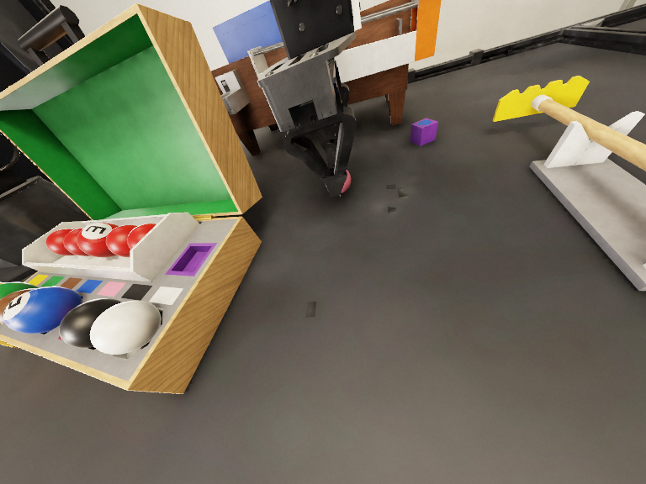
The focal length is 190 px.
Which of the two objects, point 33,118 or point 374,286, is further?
point 33,118

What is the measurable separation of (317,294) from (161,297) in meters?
0.11

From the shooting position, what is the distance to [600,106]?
0.675 feet

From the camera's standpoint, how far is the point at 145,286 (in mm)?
146

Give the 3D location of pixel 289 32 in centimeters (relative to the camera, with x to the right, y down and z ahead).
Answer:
(-2.1, -13.5, 12.1)

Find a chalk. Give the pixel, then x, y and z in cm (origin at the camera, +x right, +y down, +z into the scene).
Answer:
(423, 127), at (12.3, -14.0, 23.1)

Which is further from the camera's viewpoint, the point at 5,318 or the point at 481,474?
the point at 5,318

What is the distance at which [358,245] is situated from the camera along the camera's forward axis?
168 millimetres

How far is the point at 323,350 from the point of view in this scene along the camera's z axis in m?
0.12

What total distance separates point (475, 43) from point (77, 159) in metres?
1.82

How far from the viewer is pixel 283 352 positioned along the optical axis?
0.13 m

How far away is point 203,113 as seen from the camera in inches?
5.47

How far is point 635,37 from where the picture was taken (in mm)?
257

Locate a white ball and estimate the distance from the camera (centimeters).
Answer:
(123, 332), 10.4 centimeters

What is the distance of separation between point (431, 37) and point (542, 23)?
5.478 ft

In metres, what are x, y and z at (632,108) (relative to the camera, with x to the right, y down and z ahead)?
(0.312, -0.135, 0.191)

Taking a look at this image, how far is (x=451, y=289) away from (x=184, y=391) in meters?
0.19

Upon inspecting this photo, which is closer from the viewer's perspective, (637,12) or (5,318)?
(5,318)

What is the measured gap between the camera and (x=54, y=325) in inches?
5.53
